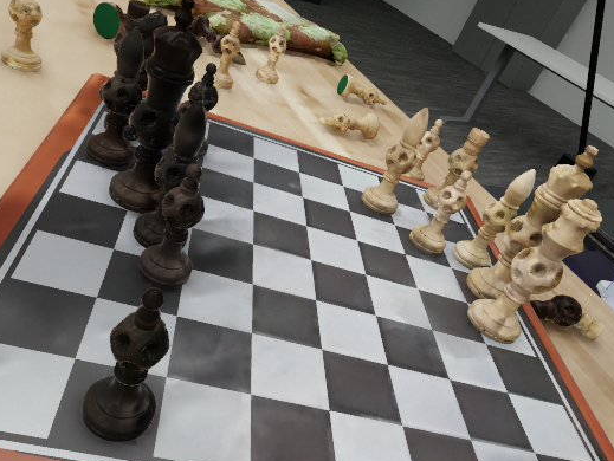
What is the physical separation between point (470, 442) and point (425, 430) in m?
0.03

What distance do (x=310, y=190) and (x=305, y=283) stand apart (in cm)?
11.9

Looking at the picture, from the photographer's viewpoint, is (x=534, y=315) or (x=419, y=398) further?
(x=534, y=315)

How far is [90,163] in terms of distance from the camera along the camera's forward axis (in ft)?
1.19

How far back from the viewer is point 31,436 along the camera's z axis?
0.674 ft

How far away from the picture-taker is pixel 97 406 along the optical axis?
214 mm

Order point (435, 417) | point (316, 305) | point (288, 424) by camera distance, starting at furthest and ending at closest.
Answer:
point (316, 305) → point (435, 417) → point (288, 424)

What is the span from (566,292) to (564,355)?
0.10 m

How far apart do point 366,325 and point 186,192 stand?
0.442 feet

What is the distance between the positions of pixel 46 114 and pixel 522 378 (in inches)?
15.21

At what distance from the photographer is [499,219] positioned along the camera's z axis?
1.384 feet

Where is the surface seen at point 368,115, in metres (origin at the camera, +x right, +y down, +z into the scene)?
(0.068, -0.128, 0.632)

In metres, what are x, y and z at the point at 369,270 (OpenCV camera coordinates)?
(0.043, 0.027, 0.386)

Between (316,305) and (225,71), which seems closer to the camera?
(316,305)

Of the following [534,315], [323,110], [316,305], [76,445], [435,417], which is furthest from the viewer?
[323,110]

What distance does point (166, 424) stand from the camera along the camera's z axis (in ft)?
0.76

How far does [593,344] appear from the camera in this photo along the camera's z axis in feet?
1.51

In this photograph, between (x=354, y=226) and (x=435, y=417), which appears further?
(x=354, y=226)

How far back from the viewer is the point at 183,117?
283mm

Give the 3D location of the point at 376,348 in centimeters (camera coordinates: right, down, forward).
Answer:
(4.0, 6.7, 32.2)

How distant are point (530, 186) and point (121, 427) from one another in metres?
0.32

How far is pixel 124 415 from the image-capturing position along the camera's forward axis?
0.21 m

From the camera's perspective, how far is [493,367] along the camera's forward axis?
350 millimetres
